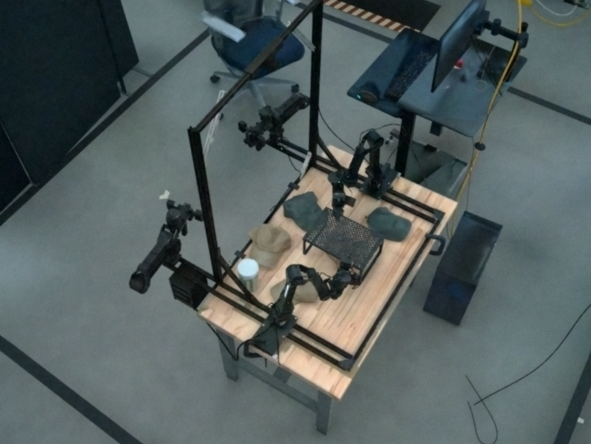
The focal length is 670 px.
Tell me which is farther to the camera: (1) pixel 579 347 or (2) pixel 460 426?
(1) pixel 579 347

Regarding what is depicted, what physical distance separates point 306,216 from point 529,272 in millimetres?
1664

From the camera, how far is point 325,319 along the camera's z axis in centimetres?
308.3

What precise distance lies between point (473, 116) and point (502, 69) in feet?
1.417

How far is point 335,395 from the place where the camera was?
2.873 meters

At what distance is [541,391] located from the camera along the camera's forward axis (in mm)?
3742

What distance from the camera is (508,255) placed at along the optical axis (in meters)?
4.262

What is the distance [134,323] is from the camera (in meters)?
3.962

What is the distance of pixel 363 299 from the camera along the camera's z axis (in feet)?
10.315

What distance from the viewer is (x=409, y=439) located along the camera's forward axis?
3.578m

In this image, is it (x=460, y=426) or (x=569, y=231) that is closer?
(x=460, y=426)

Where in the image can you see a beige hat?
[274,240]

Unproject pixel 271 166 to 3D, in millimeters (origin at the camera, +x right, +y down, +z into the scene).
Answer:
(-170, -386, 4675)

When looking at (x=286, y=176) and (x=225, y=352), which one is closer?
(x=225, y=352)

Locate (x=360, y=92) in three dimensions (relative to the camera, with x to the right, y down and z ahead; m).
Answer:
(0.368, -0.726, 3.791)

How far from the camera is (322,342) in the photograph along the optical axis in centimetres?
299.5

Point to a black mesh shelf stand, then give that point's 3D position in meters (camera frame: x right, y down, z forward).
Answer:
(372, 249), at (0.357, 0.128, 3.098)

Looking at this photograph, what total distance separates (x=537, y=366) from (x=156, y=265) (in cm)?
223.7

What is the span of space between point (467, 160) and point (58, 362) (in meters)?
2.976
